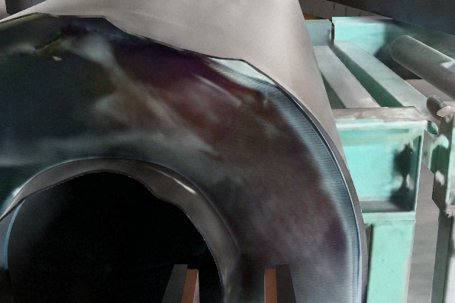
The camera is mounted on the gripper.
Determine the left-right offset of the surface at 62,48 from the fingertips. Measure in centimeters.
left: 4.3 centimeters
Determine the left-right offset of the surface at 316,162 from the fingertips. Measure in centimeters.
right: 2.4 centimeters
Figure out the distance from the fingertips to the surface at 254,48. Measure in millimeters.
about 68 millimeters
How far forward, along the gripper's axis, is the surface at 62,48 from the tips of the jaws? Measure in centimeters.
about 1.3 centimeters
